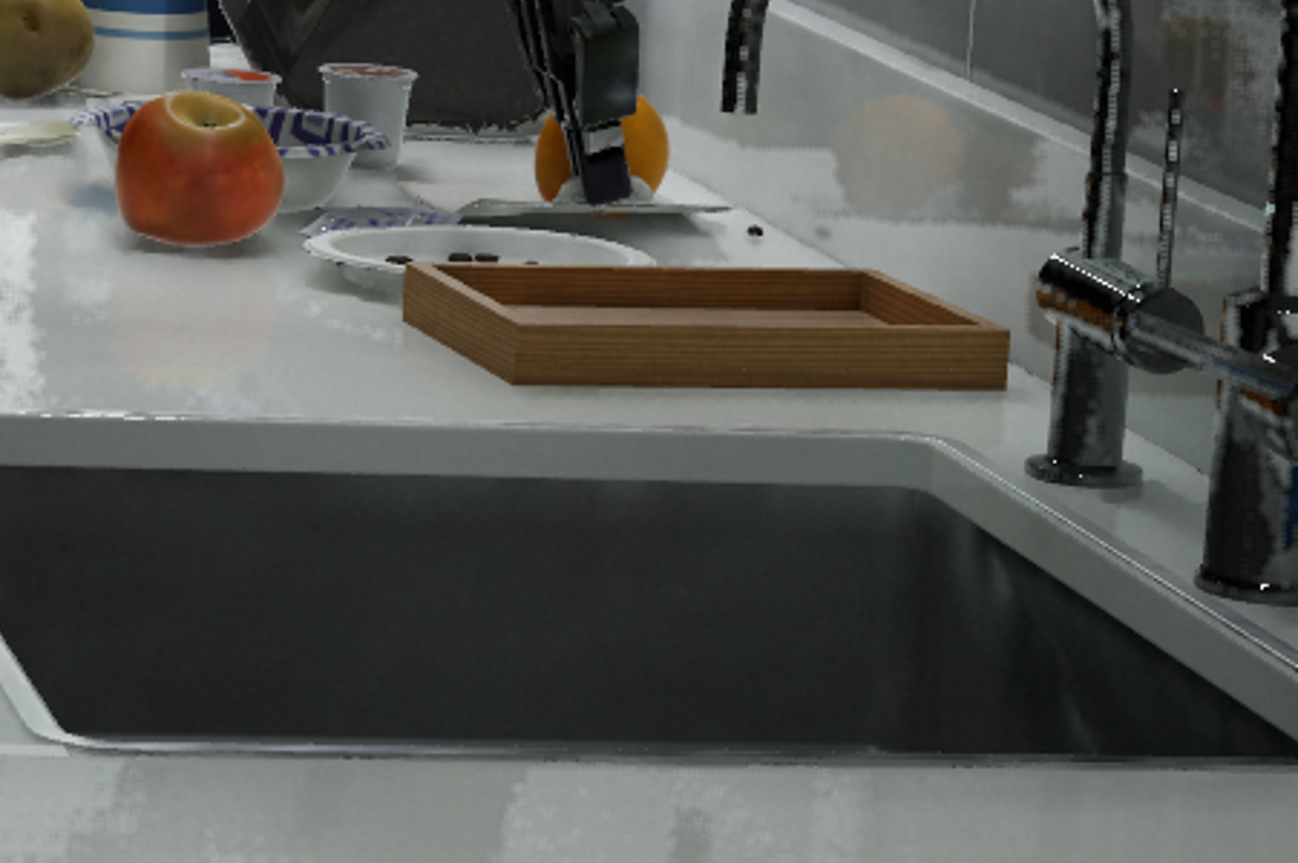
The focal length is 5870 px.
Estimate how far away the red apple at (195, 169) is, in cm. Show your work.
Physical size ≈ 7.4 cm
Edge pixels: (115, 169), (282, 169)
Size in pixels = 282 - 115 = 167 px
Distance = focal length · physical size / size in pixels = 5870 · 7.4 / 167 = 260.1 cm
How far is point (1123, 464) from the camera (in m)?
2.19
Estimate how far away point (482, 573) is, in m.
2.24
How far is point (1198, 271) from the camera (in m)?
2.22
